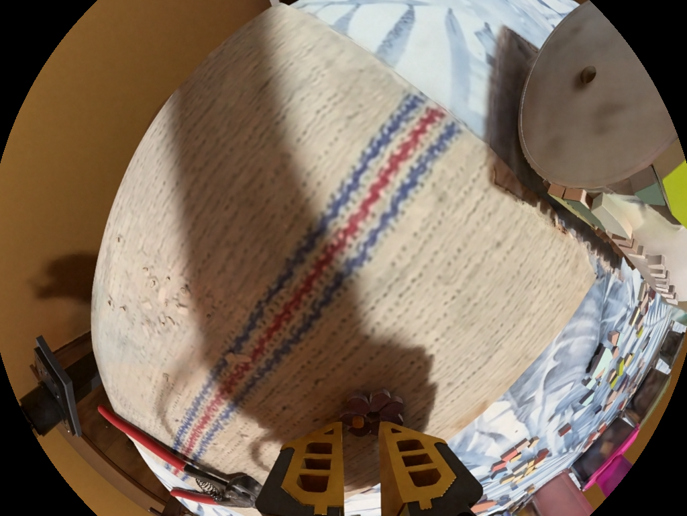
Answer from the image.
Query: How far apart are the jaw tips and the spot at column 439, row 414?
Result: 2.0 inches
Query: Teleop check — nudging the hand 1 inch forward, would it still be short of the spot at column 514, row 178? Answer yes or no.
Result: no
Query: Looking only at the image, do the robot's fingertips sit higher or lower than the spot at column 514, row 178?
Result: lower
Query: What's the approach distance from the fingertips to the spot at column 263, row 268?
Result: 0.6 inches
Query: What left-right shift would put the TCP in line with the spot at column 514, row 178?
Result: right: 3.0 inches
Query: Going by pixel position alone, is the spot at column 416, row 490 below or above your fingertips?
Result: below
